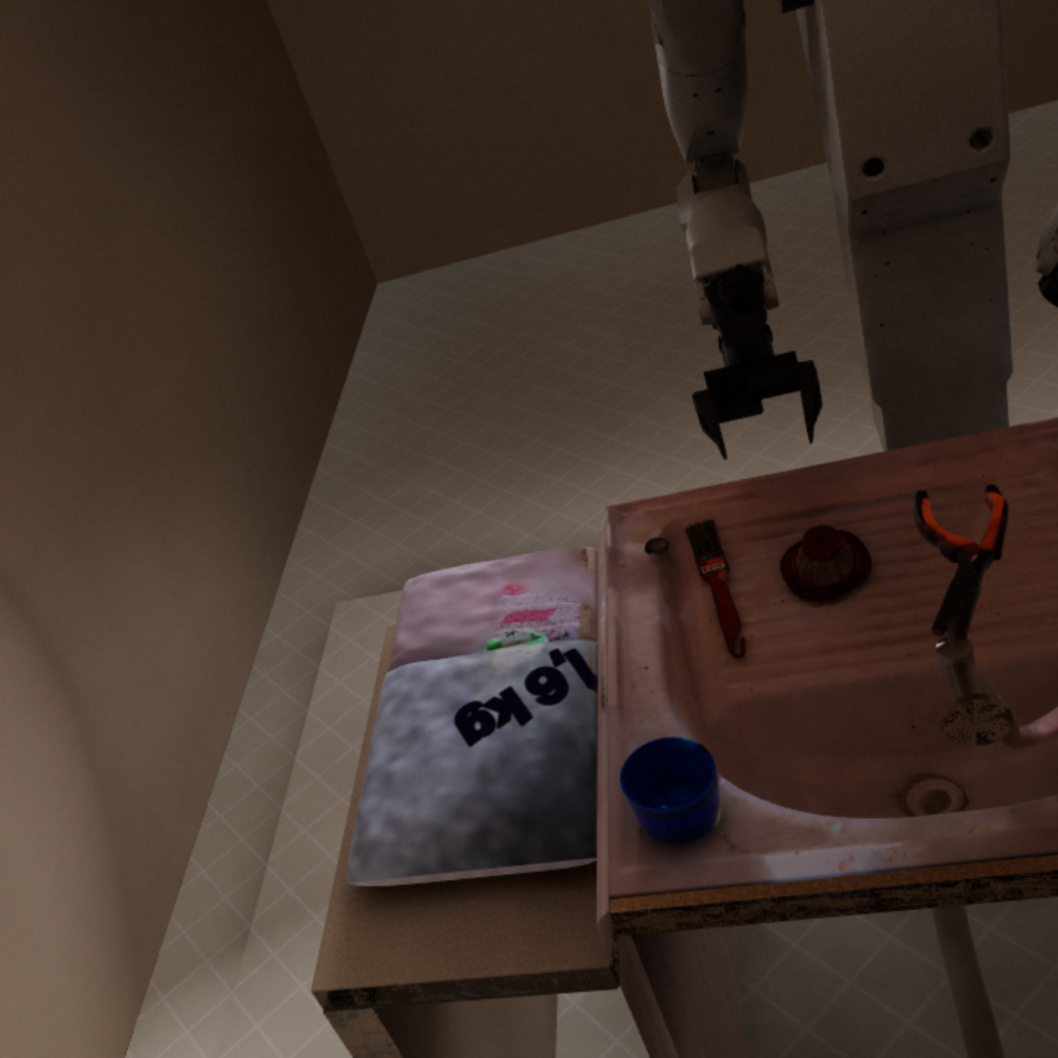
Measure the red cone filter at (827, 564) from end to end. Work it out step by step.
Physical span ~ 11.0 cm
Edges: (795, 594), (857, 536)
Span in the image = sqrt((857 - 795)**2 + (594 - 536)**2) = 85 px
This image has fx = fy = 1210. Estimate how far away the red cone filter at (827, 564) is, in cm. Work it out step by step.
Depth = focal length * physical span / span in the image = 1210 * 11.0 / 85 = 156.6 cm
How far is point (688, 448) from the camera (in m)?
3.228
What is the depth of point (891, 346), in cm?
165.9
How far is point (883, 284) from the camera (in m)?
1.607
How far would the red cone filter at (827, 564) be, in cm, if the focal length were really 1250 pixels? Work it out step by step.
Depth = focal length * physical span / span in the image = 1250 * 11.0 / 85 = 161.8 cm
